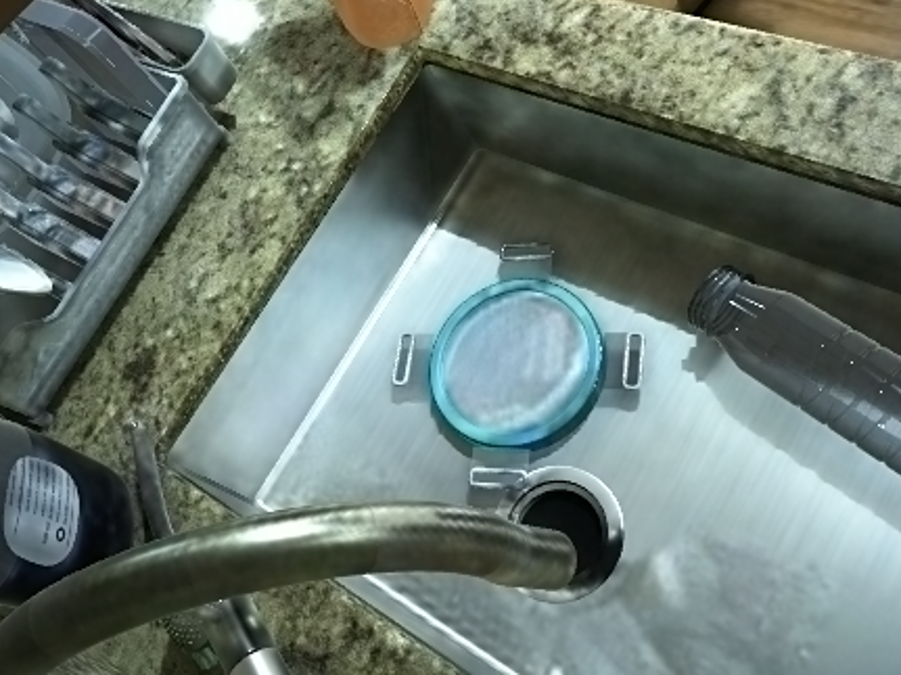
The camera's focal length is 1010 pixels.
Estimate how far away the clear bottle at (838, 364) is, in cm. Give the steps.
Actual size ≈ 6.7 cm
Edge pixels: (807, 413), (860, 332)
Apparent size = √((860 - 807)² + (413 - 332)²) = 97 px
Distance from the camera = focal length × actual size / apparent size = 1010 × 6.7 / 97 = 69.8 cm
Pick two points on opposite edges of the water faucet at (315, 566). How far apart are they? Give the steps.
Actual size ≈ 18.5 cm
Edge pixels: (6, 617), (549, 528)
Apparent size = √((549 - 6)² + (617 - 528)²) = 550 px
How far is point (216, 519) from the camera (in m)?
0.714
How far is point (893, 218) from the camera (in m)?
0.658
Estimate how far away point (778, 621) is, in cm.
69.0
